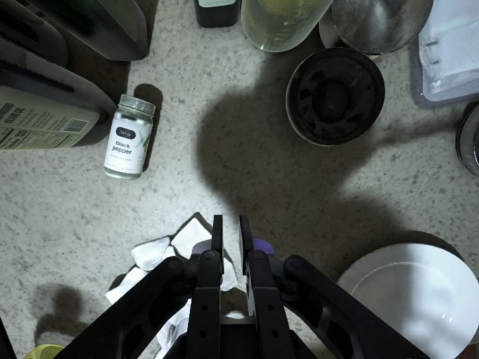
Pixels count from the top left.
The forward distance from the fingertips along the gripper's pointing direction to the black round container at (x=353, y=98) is 96 mm.
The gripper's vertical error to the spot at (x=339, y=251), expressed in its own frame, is 124 mm down.
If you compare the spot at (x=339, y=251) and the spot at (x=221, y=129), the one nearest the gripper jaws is the spot at (x=221, y=129).
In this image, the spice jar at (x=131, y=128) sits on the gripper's left.
